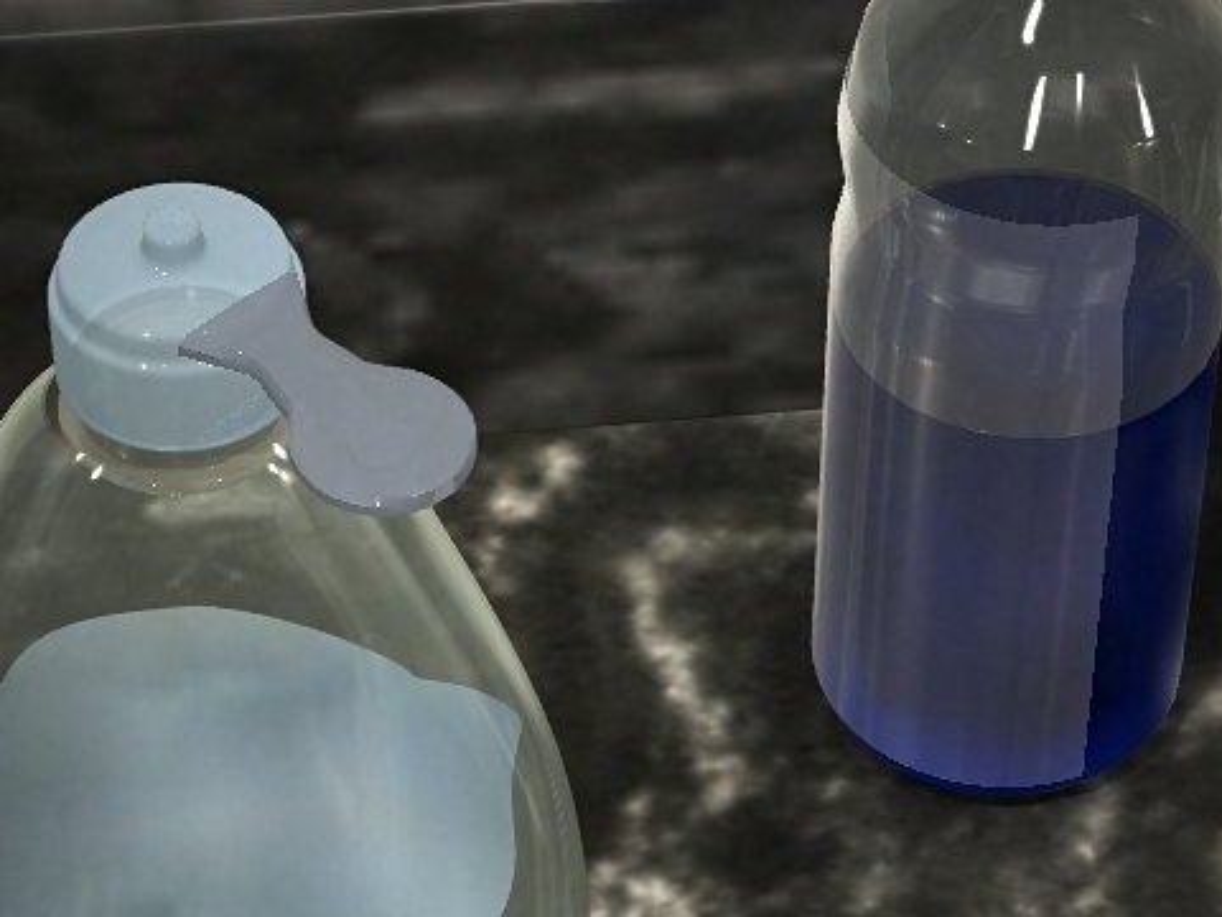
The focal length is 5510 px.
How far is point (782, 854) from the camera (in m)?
0.915
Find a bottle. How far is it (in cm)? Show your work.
Pixel: (1024, 531)
Edges: (825, 382), (1213, 403)
Span in the image = sqrt((1213 - 825)^2 + (403 - 382)^2) = 389 px
Real span: about 6.2 cm
Depth = focal length * real span / span in the image = 5510 * 6.2 / 389 = 87.8 cm
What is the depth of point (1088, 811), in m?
0.924
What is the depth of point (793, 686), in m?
0.942
